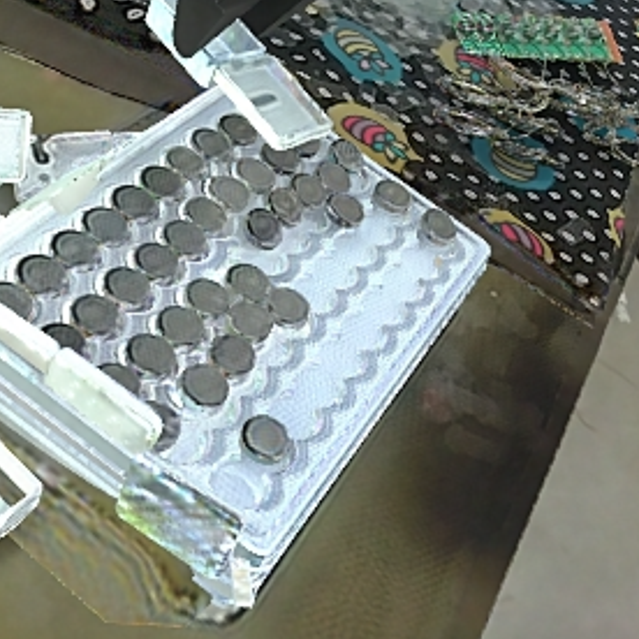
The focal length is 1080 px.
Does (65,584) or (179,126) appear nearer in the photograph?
(65,584)

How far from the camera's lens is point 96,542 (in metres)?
0.233

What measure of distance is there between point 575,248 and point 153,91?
5.85 inches

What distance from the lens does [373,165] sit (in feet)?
1.031

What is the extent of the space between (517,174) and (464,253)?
0.275ft

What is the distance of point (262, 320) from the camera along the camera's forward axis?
259 mm

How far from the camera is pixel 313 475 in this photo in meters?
0.240

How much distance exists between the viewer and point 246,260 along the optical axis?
27.6 centimetres

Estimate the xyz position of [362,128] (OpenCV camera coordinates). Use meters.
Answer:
(0.014, -0.064, 0.357)

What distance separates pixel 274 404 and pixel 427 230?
3.11 inches

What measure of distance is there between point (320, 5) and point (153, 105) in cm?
9.9

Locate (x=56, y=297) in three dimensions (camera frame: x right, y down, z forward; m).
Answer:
(-0.059, -0.005, 0.248)

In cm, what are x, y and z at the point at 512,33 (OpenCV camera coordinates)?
(7.8, -11.5, 42.5)

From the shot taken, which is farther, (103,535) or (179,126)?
(179,126)

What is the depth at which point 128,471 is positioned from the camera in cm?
22.7

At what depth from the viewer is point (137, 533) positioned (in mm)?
234

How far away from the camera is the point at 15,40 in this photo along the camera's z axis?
1.076 ft

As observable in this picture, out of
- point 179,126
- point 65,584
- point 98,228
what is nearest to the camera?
point 65,584

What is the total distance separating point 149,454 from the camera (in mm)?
225

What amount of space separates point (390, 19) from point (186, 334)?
0.688 feet

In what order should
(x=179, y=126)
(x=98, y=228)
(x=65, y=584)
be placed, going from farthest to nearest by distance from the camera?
(x=179, y=126)
(x=98, y=228)
(x=65, y=584)
